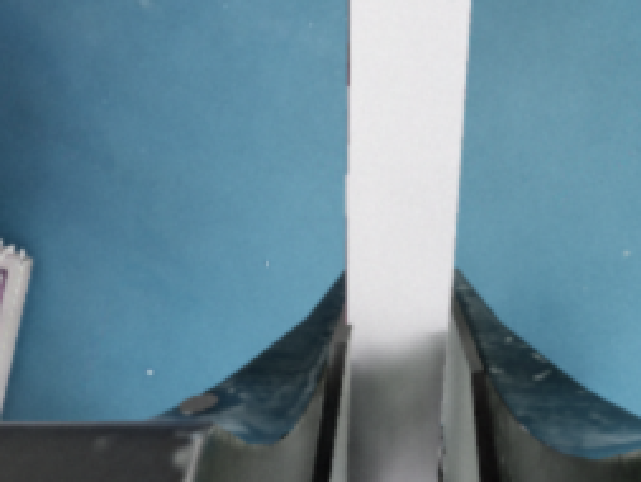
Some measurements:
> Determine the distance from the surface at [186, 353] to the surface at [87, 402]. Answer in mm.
119
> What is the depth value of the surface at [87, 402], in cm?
58.8
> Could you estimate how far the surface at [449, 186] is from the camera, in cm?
9.3
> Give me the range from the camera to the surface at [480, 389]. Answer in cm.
8.5
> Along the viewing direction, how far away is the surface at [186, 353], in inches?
21.2
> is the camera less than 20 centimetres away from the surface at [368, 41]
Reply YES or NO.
YES
